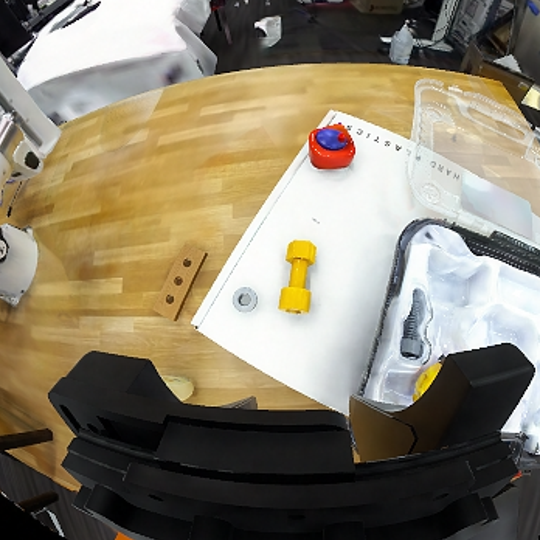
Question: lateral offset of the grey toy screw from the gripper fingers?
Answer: Right by 3.3 inches

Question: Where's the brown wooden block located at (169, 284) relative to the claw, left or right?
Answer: Left

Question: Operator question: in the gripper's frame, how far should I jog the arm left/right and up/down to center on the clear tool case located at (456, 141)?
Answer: Right by 8.8 inches; up by 6.6 inches

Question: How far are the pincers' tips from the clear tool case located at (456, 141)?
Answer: ~15.0 inches

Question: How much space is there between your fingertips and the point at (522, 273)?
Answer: ~9.7 inches

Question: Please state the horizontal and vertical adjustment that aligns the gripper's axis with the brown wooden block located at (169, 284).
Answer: Left by 7.6 inches; down by 1.7 inches

